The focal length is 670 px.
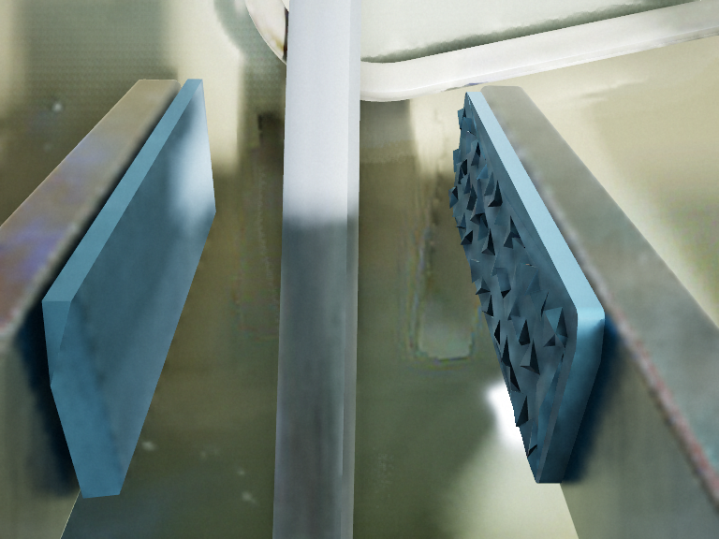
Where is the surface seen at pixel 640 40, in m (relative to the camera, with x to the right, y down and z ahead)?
(0.040, -0.033, 0.096)

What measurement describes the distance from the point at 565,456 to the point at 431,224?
84mm

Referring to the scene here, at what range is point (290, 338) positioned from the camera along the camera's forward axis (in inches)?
3.43

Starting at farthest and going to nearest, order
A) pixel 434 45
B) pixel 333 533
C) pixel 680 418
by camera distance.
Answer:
pixel 434 45 → pixel 333 533 → pixel 680 418

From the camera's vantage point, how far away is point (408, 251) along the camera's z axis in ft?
0.446

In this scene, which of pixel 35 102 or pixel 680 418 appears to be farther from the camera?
pixel 35 102

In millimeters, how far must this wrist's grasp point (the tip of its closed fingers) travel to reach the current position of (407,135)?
42

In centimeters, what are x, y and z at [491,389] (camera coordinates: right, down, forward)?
(2.7, 2.5, 13.7)

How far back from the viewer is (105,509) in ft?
0.448

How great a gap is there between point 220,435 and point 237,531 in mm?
20

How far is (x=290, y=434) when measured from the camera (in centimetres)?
8.6

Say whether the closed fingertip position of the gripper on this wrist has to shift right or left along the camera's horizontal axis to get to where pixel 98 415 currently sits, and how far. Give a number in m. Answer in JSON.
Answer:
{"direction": "left", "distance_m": 0.016}

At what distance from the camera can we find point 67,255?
5.3 cm

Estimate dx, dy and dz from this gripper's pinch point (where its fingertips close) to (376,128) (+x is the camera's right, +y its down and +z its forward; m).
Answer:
(0.007, -0.011, 0.039)

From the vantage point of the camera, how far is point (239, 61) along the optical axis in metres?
0.134

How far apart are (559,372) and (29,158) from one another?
0.391 feet

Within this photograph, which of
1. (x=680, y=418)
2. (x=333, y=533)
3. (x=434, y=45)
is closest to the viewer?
(x=680, y=418)

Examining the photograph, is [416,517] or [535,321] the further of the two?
[416,517]

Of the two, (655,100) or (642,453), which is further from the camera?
(655,100)

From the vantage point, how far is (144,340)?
0.211ft

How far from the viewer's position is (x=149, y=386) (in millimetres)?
66

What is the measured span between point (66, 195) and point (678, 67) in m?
0.123

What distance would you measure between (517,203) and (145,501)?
0.107 metres

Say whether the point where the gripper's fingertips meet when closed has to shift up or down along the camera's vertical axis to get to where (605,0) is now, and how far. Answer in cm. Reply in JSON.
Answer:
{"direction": "up", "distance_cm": 3.1}

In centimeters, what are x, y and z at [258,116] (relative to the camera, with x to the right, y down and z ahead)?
(-2.0, -3.1, 13.5)

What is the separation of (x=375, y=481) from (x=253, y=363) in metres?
0.035

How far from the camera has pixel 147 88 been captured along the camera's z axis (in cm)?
8.7
